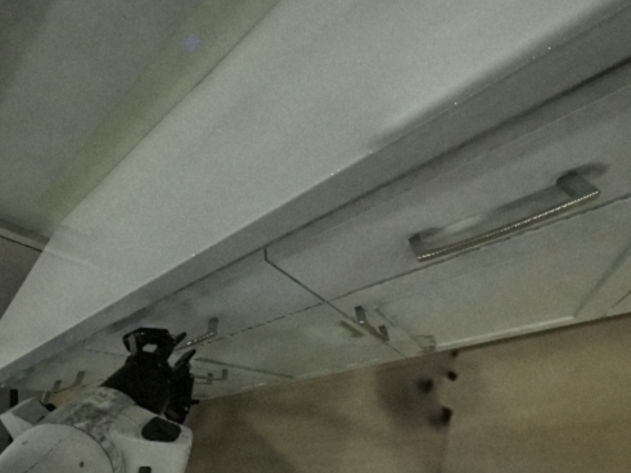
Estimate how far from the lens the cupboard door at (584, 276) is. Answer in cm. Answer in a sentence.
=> From the viewpoint of this photo, the cupboard door at (584, 276) is 50.5 centimeters away.
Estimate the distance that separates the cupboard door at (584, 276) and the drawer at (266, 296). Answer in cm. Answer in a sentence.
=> The distance separating the cupboard door at (584, 276) and the drawer at (266, 296) is roughly 56.2 centimeters.
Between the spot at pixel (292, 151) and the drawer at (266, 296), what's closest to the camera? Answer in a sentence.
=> Out of the spot at pixel (292, 151) and the drawer at (266, 296), closest to the camera is the spot at pixel (292, 151).
